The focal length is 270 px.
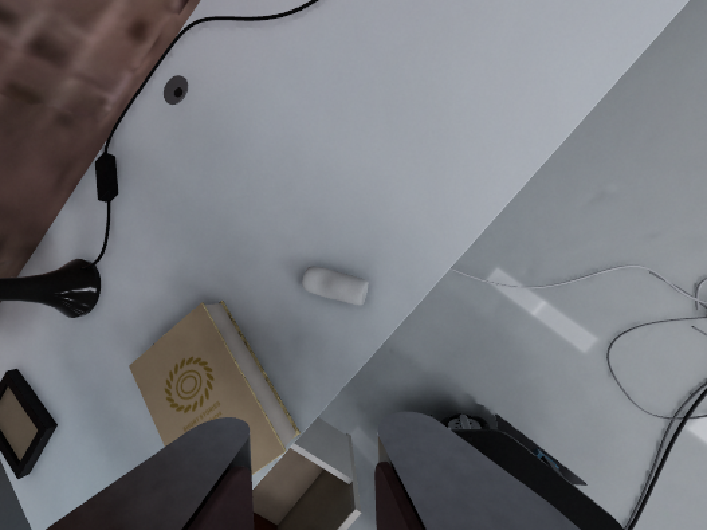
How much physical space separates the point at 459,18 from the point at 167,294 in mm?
578

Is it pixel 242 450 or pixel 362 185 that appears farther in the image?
pixel 362 185

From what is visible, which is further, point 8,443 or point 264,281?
point 8,443

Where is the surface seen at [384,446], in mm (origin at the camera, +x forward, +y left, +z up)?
(79, -8, -50)

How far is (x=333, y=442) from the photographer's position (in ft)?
2.114

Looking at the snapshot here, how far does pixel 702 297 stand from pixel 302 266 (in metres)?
1.205

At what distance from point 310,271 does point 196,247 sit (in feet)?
0.698

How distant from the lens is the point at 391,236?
1.161 feet

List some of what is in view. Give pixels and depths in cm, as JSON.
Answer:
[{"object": "table lamp", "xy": [82, 297], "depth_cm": 44.2}]

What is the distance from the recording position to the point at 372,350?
351 millimetres

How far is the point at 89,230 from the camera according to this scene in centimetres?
47.5

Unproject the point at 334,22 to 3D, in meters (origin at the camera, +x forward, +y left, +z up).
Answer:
(0.388, 0.031, 0.362)

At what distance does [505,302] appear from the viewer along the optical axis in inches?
38.95

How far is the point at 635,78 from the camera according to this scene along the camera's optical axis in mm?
939

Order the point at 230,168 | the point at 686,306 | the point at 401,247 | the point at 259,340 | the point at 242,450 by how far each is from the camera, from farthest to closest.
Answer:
the point at 686,306
the point at 230,168
the point at 259,340
the point at 401,247
the point at 242,450

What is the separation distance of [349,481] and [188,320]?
483 millimetres

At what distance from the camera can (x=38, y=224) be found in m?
0.482

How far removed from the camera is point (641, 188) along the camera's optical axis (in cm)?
92.2
